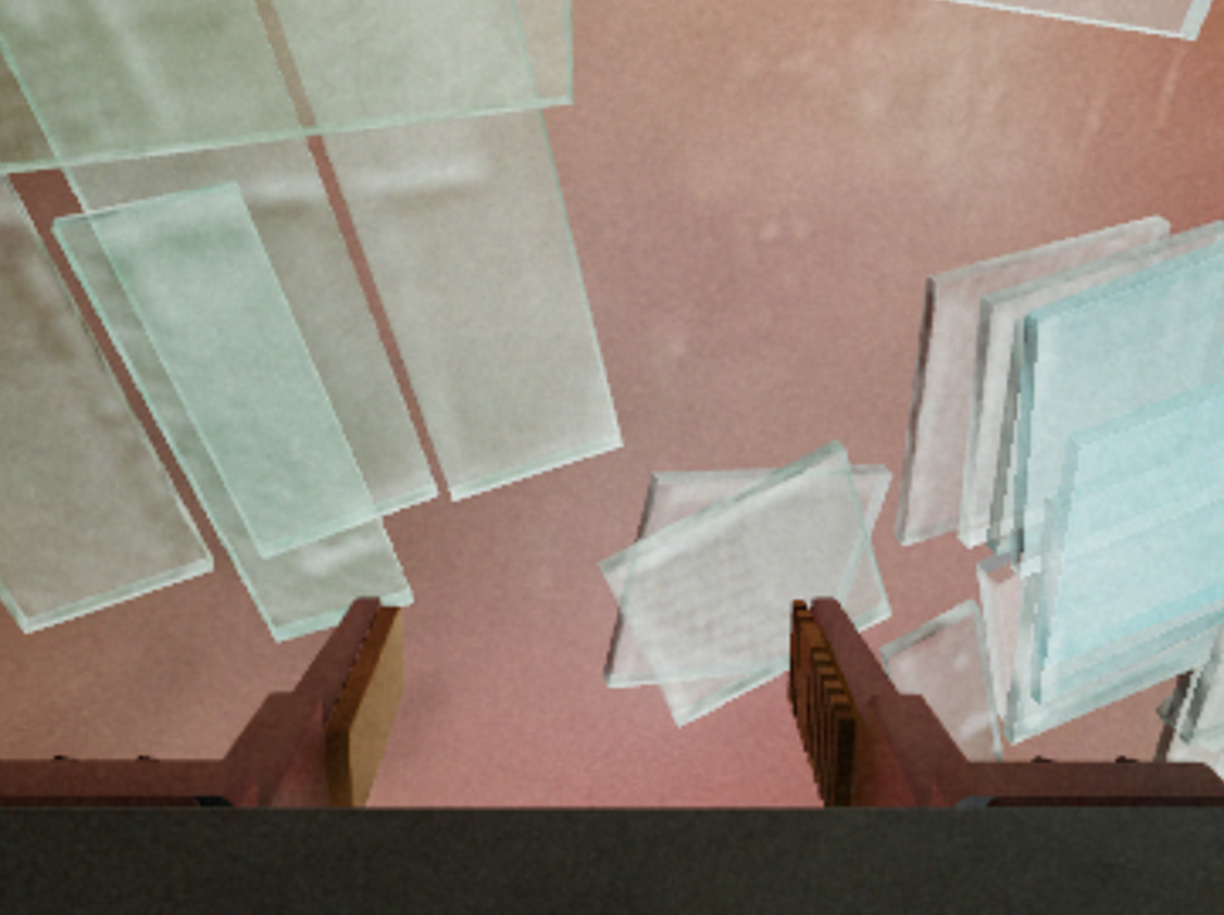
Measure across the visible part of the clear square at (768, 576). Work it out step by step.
Real size ~ 5.0 cm
Edges: (637, 645), (867, 525)
Apparent size = sqrt((867 - 637)**2 + (645 - 525)**2) = 259 px
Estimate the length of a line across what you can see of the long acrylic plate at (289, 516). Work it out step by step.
Real size ~ 2.4 cm
Edges: (166, 439), (318, 374)
Apparent size = sqrt((318 - 166)**2 + (439 - 374)**2) = 165 px
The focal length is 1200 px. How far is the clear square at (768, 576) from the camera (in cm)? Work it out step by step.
Distance = focal length * real size / apparent size = 1200 * 5.0 / 259 = 23.2 cm
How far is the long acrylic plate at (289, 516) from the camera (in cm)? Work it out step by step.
Distance = focal length * real size / apparent size = 1200 * 2.4 / 165 = 17.5 cm
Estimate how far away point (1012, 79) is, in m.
0.197
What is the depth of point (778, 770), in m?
0.278
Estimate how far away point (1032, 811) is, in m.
0.097
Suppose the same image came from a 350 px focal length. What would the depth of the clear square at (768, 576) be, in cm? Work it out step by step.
Distance = focal length * real size / apparent size = 350 * 5.0 / 259 = 6.8 cm
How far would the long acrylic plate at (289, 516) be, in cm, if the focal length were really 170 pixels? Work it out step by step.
Distance = focal length * real size / apparent size = 170 * 2.4 / 165 = 2.5 cm
